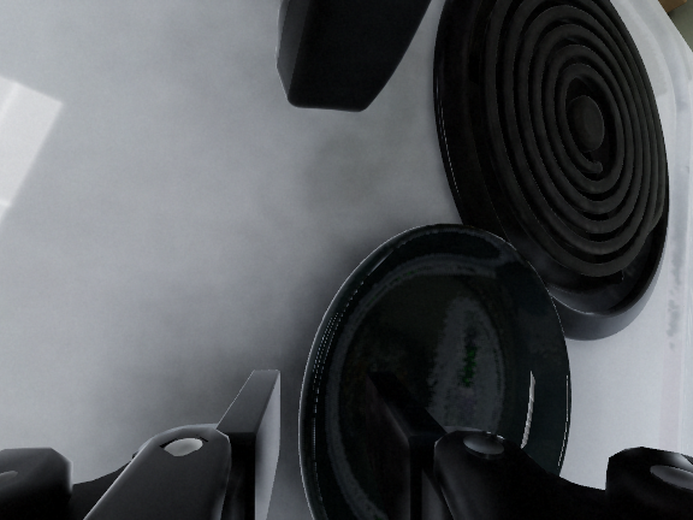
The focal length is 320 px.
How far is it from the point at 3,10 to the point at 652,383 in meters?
0.381

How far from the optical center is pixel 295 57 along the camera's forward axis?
0.060 metres

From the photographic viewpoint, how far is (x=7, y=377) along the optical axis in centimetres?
6.8

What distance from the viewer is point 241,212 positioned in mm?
102

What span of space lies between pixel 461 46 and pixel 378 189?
0.086 meters

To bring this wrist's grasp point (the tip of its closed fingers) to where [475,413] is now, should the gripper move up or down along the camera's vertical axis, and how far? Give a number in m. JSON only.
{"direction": "down", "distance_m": 0.027}

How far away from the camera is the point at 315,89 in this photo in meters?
0.066

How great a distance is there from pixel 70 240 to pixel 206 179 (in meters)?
0.041

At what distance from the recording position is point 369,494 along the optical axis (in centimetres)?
11.4

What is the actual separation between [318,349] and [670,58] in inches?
16.29

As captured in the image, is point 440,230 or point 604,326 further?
point 604,326

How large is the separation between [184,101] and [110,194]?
0.037 metres

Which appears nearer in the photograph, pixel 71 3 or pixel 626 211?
pixel 71 3

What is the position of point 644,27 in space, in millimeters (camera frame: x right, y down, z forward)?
(240, -192, 294)

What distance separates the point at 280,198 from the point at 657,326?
0.299 m

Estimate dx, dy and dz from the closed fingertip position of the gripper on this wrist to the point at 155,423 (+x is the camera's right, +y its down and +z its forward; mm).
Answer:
(-48, 7, 0)

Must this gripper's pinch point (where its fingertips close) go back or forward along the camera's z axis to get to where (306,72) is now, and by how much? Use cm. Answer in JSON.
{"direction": "back", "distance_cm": 2.3}

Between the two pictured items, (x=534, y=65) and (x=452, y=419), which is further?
(x=534, y=65)

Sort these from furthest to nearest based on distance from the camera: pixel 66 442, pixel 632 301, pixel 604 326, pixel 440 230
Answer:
1. pixel 632 301
2. pixel 604 326
3. pixel 440 230
4. pixel 66 442

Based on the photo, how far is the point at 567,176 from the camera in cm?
19.5

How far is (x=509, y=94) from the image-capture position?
168mm

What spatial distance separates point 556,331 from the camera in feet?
0.505

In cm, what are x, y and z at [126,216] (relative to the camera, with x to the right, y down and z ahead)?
(-6.4, -1.3, 8.4)

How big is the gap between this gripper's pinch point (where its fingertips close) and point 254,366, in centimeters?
2.9

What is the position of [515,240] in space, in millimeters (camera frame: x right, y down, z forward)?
(111, -14, 230)

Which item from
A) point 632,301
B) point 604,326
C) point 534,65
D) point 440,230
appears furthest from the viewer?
point 632,301

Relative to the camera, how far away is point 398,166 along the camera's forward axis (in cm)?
14.1
